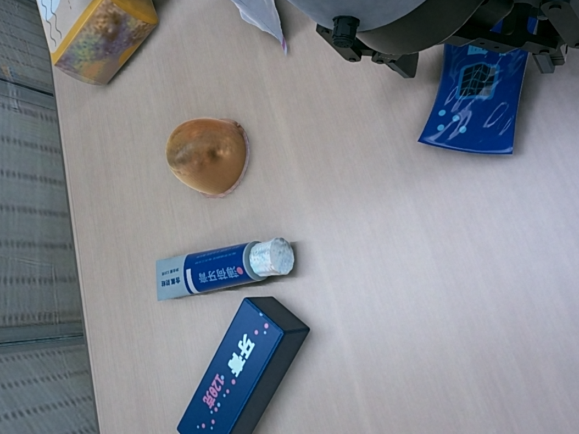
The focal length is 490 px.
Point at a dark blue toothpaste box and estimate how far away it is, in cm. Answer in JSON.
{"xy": [221, 391], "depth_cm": 41.1}
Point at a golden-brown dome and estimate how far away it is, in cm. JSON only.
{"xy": [215, 143], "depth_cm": 45.3}
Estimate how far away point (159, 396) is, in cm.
51.4
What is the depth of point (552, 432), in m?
0.30
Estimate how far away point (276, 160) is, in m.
0.46
